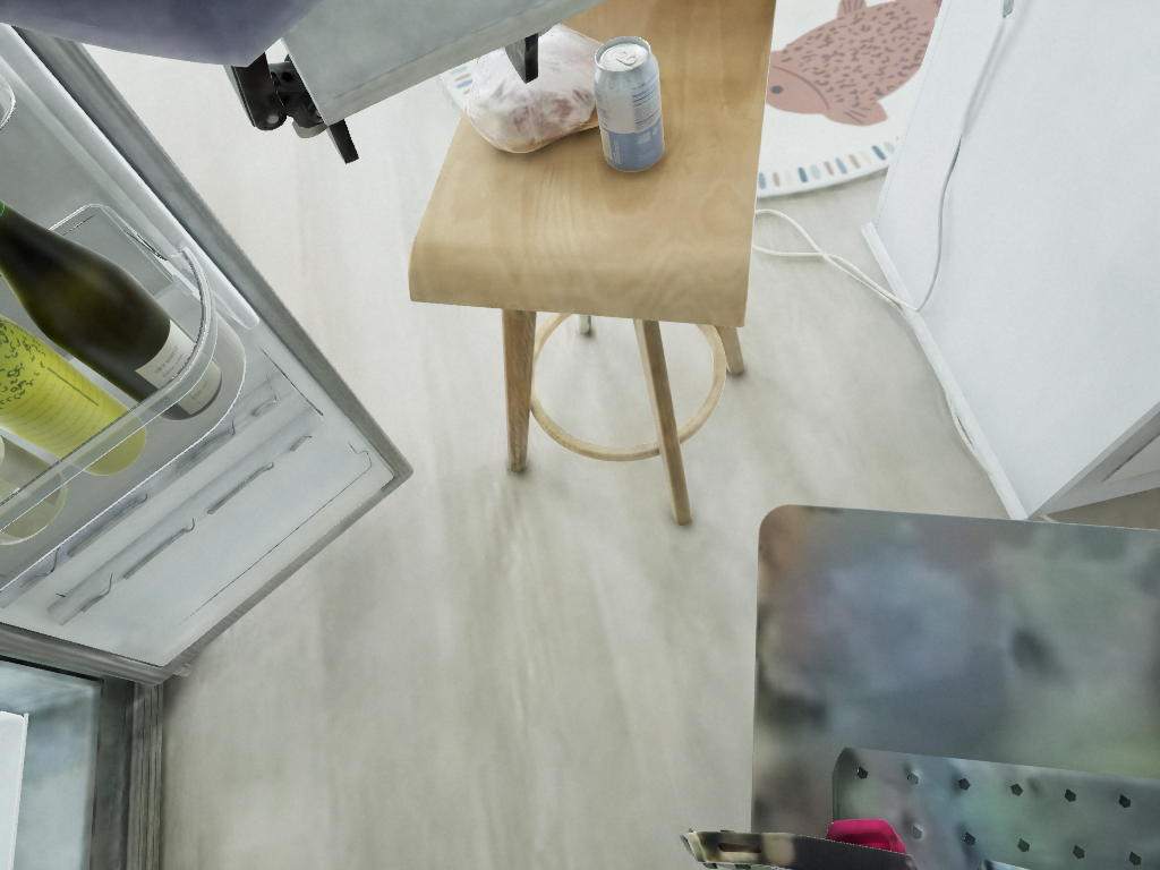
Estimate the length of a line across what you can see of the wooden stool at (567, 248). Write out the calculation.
True span: about 34.9 cm
Opposite edges: (415, 235), (750, 264)
Span in the image = sqrt((750 - 415)^2 + (264 - 235)^2) = 336 px
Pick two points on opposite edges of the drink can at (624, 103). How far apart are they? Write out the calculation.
True span: about 6.6 cm
Opposite edges: (596, 106), (661, 101)
Span in the image = sqrt((661 - 596)^2 + (106 - 101)^2) = 65 px
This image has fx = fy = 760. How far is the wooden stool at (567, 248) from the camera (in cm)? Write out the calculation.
Depth = focal length * true span / span in the image = 760 * 34.9 / 336 = 78.9 cm
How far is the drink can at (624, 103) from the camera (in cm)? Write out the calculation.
Depth = focal length * true span / span in the image = 760 * 6.6 / 65 = 77.2 cm
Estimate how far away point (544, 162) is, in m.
0.852
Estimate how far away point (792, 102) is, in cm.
164.1
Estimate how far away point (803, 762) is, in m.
0.420
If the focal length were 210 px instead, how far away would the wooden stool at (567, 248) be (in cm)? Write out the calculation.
Depth = focal length * true span / span in the image = 210 * 34.9 / 336 = 21.8 cm
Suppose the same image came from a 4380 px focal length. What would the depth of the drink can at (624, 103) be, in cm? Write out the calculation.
Depth = focal length * true span / span in the image = 4380 * 6.6 / 65 = 444.7 cm
